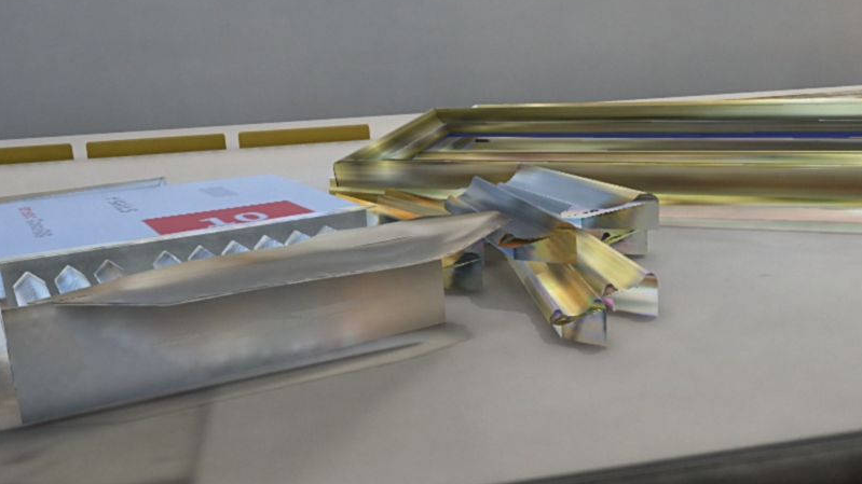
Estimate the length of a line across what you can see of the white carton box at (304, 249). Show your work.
Actual size ≈ 14.2 cm
Opposite edges: (0, 315), (478, 212)
Size in pixels = √((478 − 0)² + (315 − 212)²) = 489 px
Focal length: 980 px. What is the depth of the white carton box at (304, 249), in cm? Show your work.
Depth = focal length × actual size ÷ size in pixels = 980 × 14.2 ÷ 489 = 28.5 cm
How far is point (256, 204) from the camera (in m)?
0.374
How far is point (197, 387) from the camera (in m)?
0.267
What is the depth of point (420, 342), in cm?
29.7
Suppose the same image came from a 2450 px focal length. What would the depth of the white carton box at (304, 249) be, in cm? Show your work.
Depth = focal length × actual size ÷ size in pixels = 2450 × 14.2 ÷ 489 = 71.1 cm
